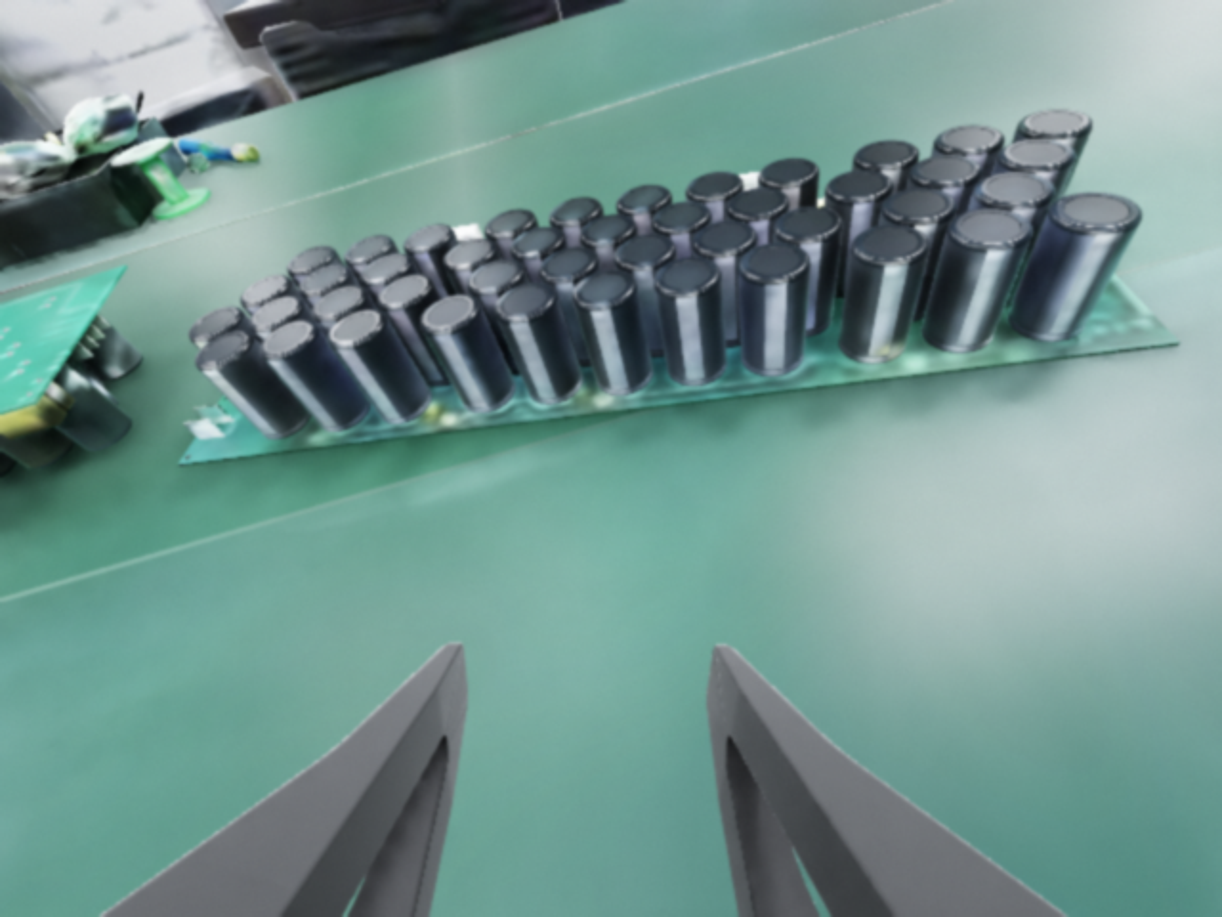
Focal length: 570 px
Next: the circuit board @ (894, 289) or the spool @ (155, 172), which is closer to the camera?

the circuit board

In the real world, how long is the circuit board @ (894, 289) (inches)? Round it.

I'd say 20 in.

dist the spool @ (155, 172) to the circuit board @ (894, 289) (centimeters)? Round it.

Around 83 cm.

